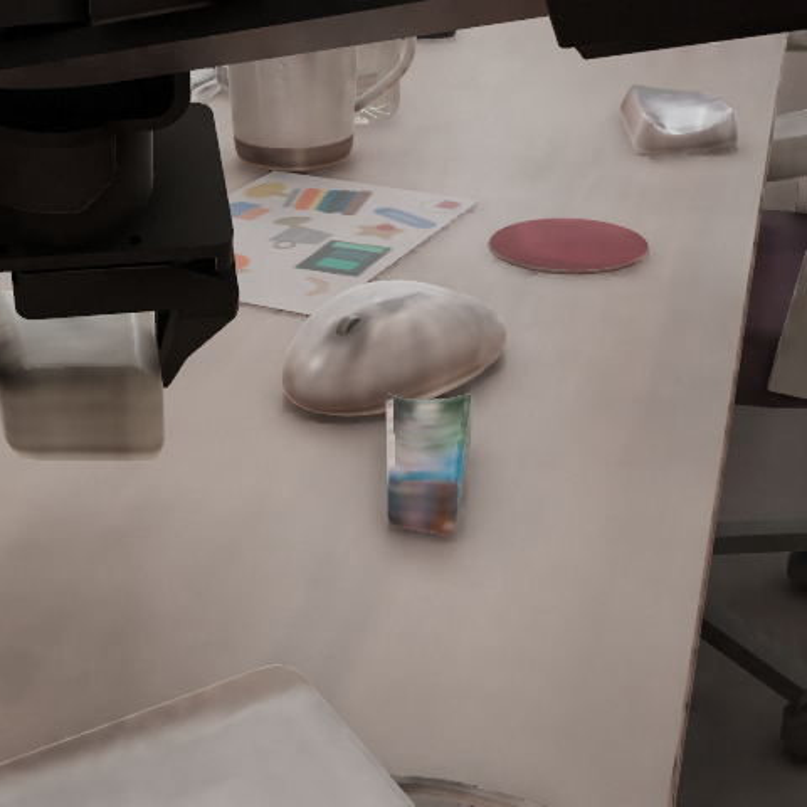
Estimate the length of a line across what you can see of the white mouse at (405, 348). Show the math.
True size ≈ 10.5 cm
Edges: (289, 348), (502, 348)
Size in the image = 502 - 289 = 213 px
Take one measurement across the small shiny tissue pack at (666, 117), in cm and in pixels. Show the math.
True size ≈ 8.1 cm
Edges: (623, 121), (736, 112)
Size in the image = sqrt((736 - 623)^2 + (121 - 112)^2) = 113 px
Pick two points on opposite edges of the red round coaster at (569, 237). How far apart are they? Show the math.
True size ≈ 9.1 cm
Edges: (487, 246), (648, 246)
Size in the image = 648 - 487 = 161 px
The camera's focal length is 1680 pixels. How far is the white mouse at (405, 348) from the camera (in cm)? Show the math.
Distance from the camera = focal length * true size / size in the image = 1680 * 10.5 / 213 = 82.8 cm
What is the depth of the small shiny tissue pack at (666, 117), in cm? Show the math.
Distance from the camera = focal length * true size / size in the image = 1680 * 8.1 / 113 = 120.4 cm
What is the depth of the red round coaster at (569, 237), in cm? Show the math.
Distance from the camera = focal length * true size / size in the image = 1680 * 9.1 / 161 = 95.0 cm
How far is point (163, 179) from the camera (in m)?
0.53
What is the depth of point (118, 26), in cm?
37.9
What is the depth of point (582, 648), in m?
0.59
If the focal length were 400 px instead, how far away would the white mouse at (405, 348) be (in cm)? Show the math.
Distance from the camera = focal length * true size / size in the image = 400 * 10.5 / 213 = 19.7 cm
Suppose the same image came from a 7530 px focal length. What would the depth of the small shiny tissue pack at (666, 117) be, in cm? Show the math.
Distance from the camera = focal length * true size / size in the image = 7530 * 8.1 / 113 = 539.8 cm
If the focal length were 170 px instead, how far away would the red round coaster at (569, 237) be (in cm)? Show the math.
Distance from the camera = focal length * true size / size in the image = 170 * 9.1 / 161 = 9.6 cm
